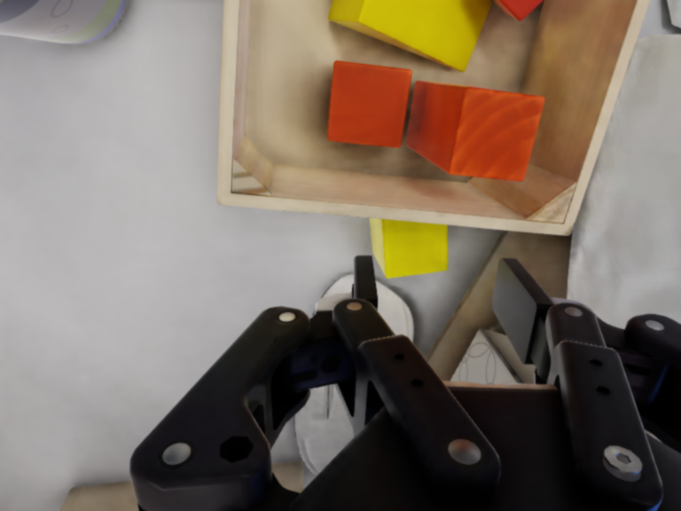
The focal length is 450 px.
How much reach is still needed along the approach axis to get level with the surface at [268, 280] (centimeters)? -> roughly 5.0 centimeters
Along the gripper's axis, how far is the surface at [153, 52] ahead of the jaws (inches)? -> roughly 1.8 inches
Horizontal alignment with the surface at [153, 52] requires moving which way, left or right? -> left
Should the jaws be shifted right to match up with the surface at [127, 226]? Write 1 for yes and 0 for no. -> 0
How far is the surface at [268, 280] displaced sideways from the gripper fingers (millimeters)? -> left by 74 millimeters
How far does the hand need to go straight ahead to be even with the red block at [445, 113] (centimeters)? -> roughly 1.3 centimeters
